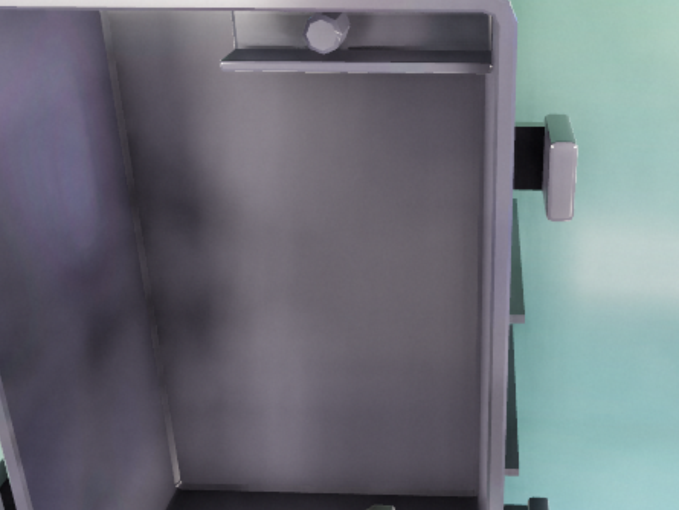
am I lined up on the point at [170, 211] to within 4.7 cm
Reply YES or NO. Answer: NO
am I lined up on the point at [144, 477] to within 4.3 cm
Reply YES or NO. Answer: NO
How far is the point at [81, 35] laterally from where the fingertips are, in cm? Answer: Left by 7.5 cm
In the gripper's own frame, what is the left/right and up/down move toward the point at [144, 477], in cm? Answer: Left by 7.5 cm, then down by 4.1 cm
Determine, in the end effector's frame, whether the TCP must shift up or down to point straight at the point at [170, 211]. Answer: Up
